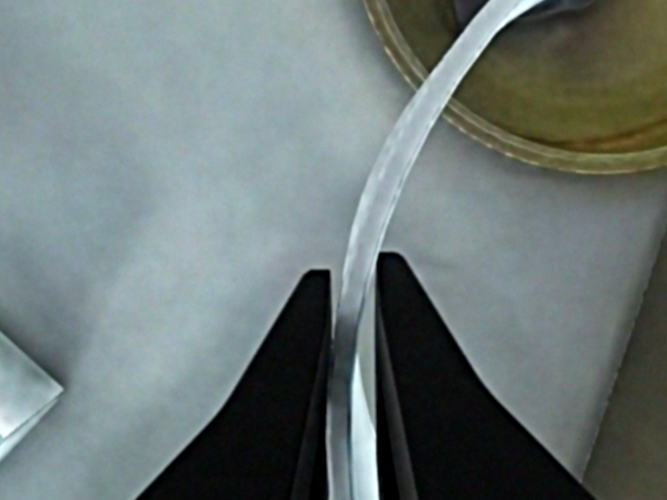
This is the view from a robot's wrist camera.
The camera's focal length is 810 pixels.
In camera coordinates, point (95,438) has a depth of 26.7 cm.
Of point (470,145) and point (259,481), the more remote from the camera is point (470,145).
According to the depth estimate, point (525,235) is 25.4 cm from the camera.
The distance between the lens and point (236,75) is 25.1 cm.
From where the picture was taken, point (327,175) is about 25.4 cm away.
